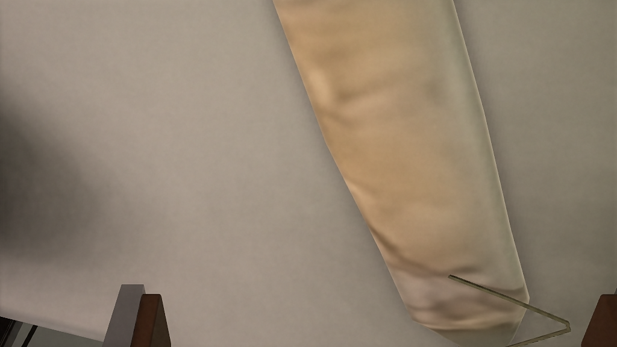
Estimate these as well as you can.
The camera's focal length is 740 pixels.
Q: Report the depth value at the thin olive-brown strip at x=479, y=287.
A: 17.5 centimeters
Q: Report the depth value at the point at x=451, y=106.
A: 14.2 centimeters
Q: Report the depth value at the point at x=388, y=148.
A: 14.9 centimeters
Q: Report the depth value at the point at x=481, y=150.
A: 15.0 centimeters
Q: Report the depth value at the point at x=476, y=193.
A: 15.6 centimeters
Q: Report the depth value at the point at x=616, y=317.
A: 11.9 centimeters
